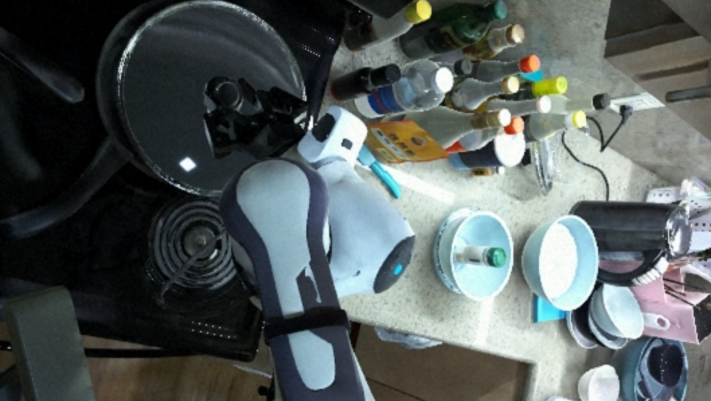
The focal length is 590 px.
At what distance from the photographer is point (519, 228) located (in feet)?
4.660

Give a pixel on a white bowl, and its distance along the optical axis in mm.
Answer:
(605, 381), 1560 mm

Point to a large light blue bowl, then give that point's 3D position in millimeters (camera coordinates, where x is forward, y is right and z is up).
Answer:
[563,303], at (1399, 485, -240)

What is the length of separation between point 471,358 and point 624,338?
39.2 centimetres

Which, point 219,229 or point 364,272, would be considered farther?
point 219,229

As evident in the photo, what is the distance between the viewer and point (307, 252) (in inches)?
19.22

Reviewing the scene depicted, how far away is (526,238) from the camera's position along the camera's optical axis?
143.4 cm

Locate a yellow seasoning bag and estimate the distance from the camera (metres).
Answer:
(389,147), 1.129 metres

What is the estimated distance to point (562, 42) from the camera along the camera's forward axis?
1.145 metres

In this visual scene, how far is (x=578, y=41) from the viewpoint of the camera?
1127mm

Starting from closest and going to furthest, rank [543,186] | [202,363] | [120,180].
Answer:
[120,180]
[543,186]
[202,363]

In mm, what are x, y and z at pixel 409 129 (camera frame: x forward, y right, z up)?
(1041, 93, 123)

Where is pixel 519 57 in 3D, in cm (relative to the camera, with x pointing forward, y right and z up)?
(124.0, 33.6, 29.3)

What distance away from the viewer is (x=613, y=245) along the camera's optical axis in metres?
1.430

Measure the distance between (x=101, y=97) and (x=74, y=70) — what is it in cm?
6.0

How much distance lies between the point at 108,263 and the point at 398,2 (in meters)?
0.572

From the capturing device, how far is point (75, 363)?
0.448 m

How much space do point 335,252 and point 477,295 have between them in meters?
0.714

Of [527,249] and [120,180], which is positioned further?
[527,249]

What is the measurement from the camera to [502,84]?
1.037 meters
